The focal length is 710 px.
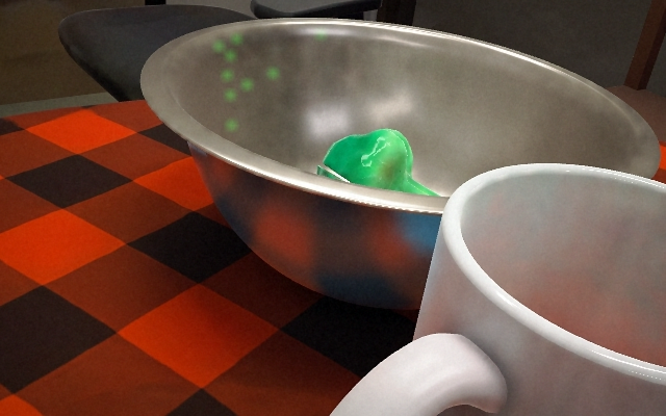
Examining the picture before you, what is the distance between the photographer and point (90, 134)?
1.261 feet

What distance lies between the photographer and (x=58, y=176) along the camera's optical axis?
1.118 ft

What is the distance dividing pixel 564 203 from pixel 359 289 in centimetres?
8.5

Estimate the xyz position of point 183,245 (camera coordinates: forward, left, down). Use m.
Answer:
(0.302, 0.064, 0.016)

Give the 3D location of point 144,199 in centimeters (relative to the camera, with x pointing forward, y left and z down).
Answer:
(33.2, 8.9, -0.4)

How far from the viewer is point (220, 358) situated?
0.802 ft

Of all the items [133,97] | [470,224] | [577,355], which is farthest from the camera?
[133,97]

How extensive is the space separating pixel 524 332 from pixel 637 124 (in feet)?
0.605

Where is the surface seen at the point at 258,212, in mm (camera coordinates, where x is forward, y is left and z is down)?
(235, 25, 2)

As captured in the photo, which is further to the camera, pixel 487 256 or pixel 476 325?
pixel 487 256

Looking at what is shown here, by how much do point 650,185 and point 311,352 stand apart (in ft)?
0.422

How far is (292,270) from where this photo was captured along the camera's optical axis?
253 mm

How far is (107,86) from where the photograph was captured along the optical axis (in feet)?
3.954

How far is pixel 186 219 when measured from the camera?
0.320 m

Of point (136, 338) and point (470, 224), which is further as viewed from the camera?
point (136, 338)

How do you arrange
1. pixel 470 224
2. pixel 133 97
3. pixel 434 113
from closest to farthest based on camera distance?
pixel 470 224 → pixel 434 113 → pixel 133 97

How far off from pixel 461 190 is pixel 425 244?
0.061 meters

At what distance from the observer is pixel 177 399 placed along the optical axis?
22.6 cm

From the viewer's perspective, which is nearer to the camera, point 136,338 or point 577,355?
point 577,355

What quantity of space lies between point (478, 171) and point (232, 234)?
12.7cm

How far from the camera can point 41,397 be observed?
220 mm

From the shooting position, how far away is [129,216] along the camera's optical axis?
0.317 m
